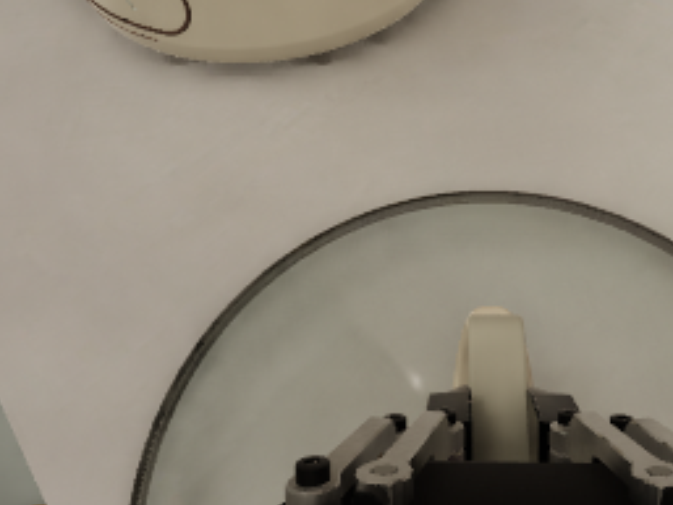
Which is at less depth: the spot at 40,187 or the spot at 483,181?
That would be the spot at 483,181.

Which is at less depth: the spot at 446,153 or the spot at 27,124?
That would be the spot at 446,153.

Which is at less depth: the spot at 354,139 or the spot at 485,325?
That would be the spot at 485,325.

How far does the camera sit from the spot at 6,307?
Approximately 14.5 inches.

how far is it the spot at 354,139 to the spot at 40,187
7.4 inches or so.

